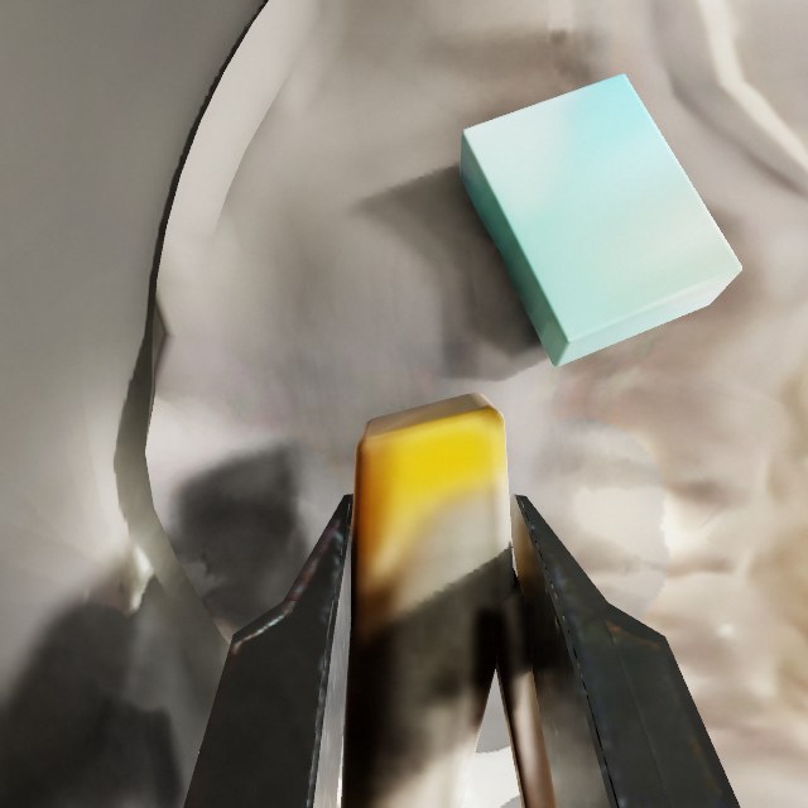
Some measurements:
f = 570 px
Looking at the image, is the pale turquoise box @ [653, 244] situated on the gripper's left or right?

right

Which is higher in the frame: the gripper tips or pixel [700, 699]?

the gripper tips

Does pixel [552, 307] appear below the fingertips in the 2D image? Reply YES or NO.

NO

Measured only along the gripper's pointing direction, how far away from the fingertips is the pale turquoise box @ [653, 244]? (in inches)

0.9 inches

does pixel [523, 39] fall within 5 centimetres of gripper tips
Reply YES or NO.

NO

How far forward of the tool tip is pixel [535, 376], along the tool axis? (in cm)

3.4 centimetres

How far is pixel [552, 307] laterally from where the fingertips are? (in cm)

2.2 centimetres to the right

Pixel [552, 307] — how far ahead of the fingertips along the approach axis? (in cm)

2.0 centimetres

